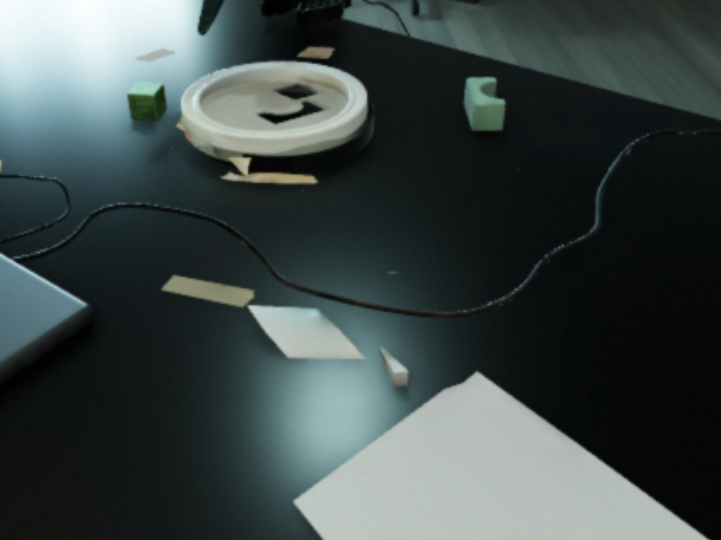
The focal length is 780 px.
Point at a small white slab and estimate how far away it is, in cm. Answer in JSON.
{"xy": [319, 342], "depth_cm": 50.9}
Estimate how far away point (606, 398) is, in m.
0.472
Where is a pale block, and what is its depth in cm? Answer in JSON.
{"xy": [482, 116], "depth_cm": 73.6}
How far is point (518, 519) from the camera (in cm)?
40.5
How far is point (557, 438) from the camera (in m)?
0.446
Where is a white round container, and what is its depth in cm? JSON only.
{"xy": [243, 104], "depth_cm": 75.6}
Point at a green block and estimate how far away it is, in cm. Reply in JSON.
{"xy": [146, 109], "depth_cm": 77.7}
